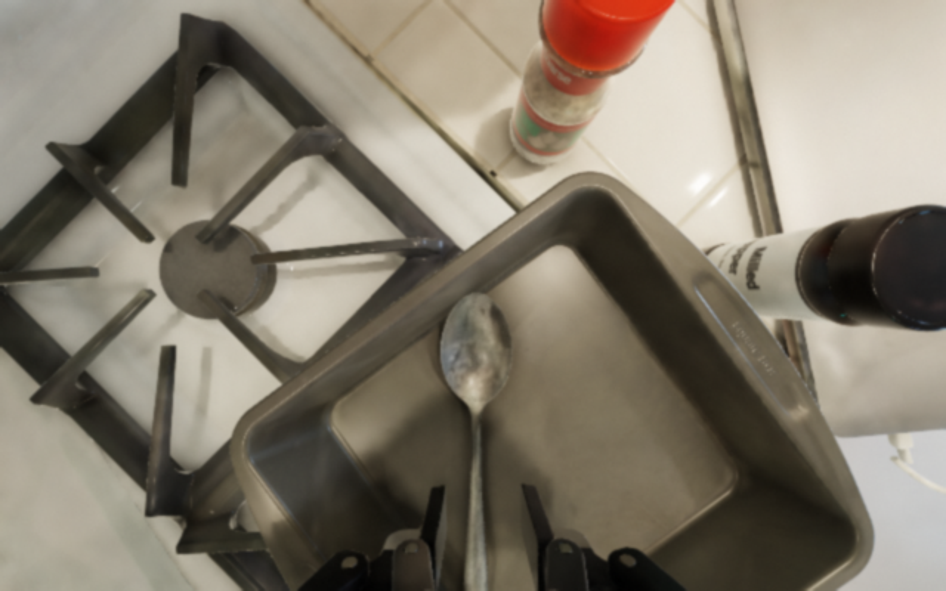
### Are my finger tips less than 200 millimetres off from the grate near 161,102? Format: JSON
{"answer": false}

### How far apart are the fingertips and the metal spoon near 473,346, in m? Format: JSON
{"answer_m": 0.078}

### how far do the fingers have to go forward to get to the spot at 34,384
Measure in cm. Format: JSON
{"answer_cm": 7.2}

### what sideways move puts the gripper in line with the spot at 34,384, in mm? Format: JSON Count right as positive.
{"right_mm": -308}

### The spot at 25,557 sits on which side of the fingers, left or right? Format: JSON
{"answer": "left"}

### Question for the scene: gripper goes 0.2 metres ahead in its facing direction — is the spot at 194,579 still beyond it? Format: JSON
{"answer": false}

